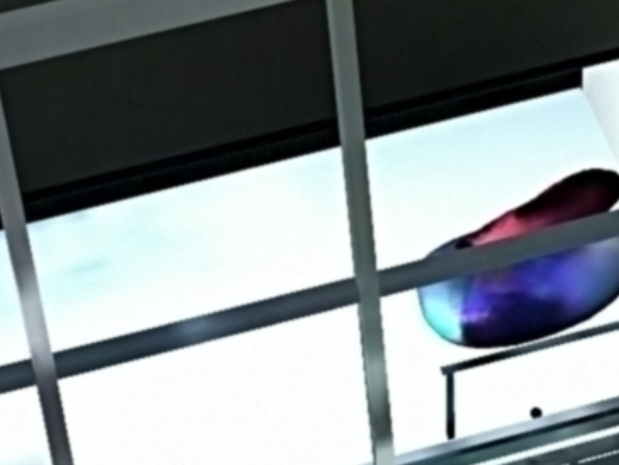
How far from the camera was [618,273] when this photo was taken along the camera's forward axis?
12.308ft

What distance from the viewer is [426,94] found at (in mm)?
3260

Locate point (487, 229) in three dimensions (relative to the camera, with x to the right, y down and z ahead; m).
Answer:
(0.206, -0.003, 3.694)

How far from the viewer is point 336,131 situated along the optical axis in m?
4.927

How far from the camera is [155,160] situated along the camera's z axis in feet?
10.562

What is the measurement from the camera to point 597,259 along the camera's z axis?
12.321ft

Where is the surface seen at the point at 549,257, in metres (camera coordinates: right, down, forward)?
(0.282, 0.030, 3.756)

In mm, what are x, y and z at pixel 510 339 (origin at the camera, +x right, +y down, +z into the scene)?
(233, 124, 3711)

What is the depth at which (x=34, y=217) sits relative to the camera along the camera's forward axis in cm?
412.3

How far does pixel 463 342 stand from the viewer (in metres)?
3.715

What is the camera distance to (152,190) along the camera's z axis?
4314 mm

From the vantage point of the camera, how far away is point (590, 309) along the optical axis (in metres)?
3.729
